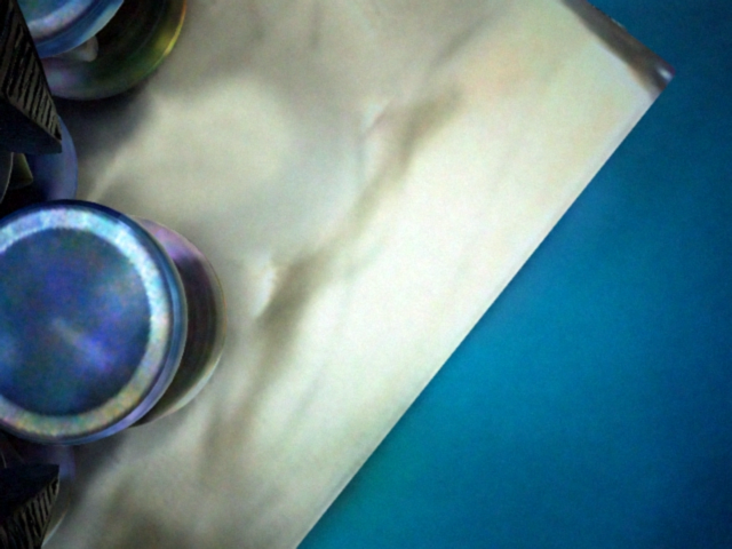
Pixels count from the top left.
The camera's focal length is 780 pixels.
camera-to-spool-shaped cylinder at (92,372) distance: 192 mm.
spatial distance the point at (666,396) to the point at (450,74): 164 mm.
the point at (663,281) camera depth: 312 mm.
